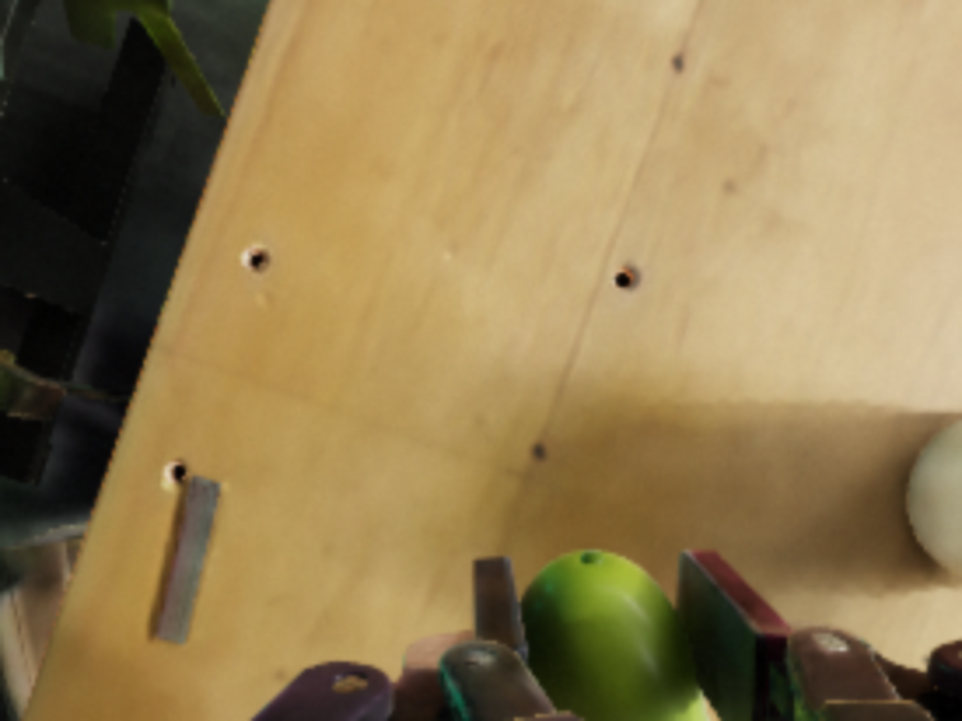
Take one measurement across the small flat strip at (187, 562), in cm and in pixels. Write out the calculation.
True size ≈ 5.9 cm
Edges: (169, 640), (207, 479)
Size in pixels = √((207 - 169)² + (640 - 479)²) = 165 px
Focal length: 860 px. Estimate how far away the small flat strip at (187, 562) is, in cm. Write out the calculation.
Depth = focal length · true size / size in pixels = 860 · 5.9 / 165 = 30.8 cm
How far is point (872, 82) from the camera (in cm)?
31.1
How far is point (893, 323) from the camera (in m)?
0.31
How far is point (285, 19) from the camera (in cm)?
30.2
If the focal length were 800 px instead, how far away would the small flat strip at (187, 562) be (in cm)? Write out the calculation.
Depth = focal length · true size / size in pixels = 800 · 5.9 / 165 = 28.6 cm
